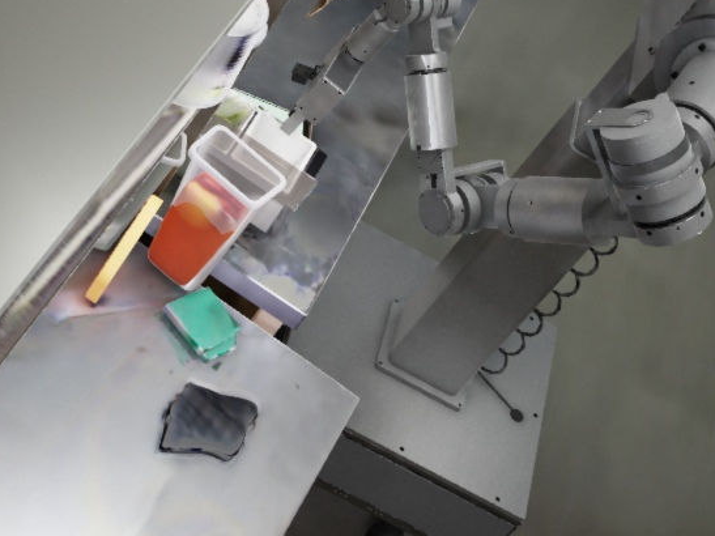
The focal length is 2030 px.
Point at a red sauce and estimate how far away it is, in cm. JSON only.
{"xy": [194, 247], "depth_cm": 299.6}
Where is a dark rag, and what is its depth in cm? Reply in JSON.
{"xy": [203, 430], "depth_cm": 289.0}
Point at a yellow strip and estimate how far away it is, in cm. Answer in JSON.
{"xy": [94, 294], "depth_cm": 293.5}
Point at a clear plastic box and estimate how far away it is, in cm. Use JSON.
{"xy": [211, 186], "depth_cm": 291.9}
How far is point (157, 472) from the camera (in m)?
2.819
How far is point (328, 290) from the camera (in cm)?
380.2
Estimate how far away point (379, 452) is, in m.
3.632
